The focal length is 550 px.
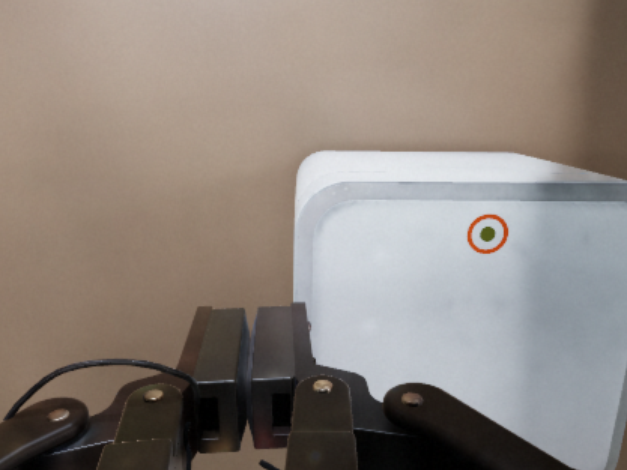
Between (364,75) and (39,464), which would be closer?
(39,464)

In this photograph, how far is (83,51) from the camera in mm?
298

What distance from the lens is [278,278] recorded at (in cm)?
34.3

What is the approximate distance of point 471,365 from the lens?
233 mm

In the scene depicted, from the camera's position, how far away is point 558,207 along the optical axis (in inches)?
8.47

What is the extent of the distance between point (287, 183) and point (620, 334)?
0.607 feet

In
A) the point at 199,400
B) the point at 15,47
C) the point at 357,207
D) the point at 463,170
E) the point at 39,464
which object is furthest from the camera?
the point at 15,47

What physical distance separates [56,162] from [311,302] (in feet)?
0.62

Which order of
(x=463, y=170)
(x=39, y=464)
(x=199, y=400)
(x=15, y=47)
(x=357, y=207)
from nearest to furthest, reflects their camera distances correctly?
(x=39, y=464)
(x=199, y=400)
(x=357, y=207)
(x=463, y=170)
(x=15, y=47)

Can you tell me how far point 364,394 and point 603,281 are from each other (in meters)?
0.15

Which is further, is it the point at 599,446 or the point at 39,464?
the point at 599,446

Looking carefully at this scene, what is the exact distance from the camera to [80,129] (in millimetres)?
310

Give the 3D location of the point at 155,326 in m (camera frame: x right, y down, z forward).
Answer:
(-0.101, 0.058, 0.347)

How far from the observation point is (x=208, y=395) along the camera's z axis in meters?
0.13

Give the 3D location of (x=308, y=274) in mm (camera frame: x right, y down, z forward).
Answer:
(-2, 15, 217)

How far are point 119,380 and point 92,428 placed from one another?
10.38 inches

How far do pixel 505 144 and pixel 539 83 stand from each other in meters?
0.04

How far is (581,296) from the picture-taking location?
226 millimetres

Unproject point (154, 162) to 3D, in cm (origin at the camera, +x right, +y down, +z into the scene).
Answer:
(-9.3, -4.2, 31.8)

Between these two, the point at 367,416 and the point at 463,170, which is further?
the point at 463,170

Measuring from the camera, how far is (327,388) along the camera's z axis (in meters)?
0.12

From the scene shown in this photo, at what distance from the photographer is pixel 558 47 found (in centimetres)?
31.3

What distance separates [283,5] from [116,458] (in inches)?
10.37
